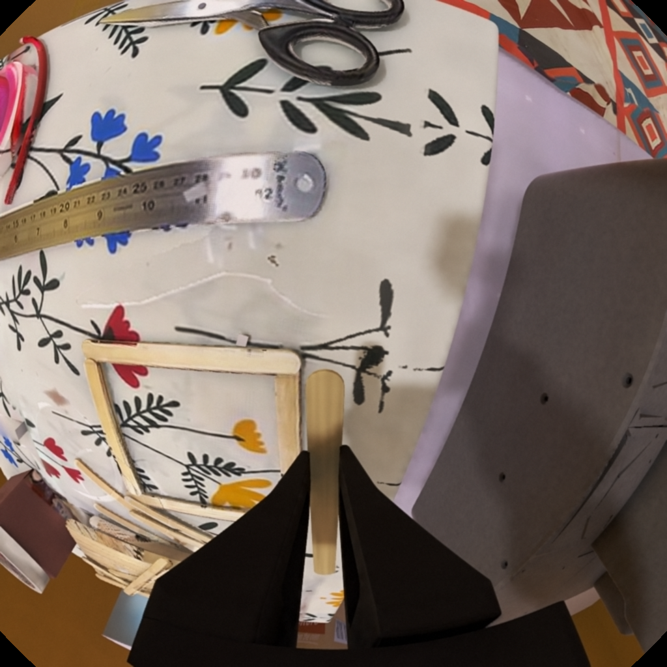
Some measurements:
sideways offset of the black handled scissors from fingertips (cm) = left: 1.5
the steel ruler sideways correction (cm) = left: 8.4
the steel ruler range from camera (cm) = 10.5
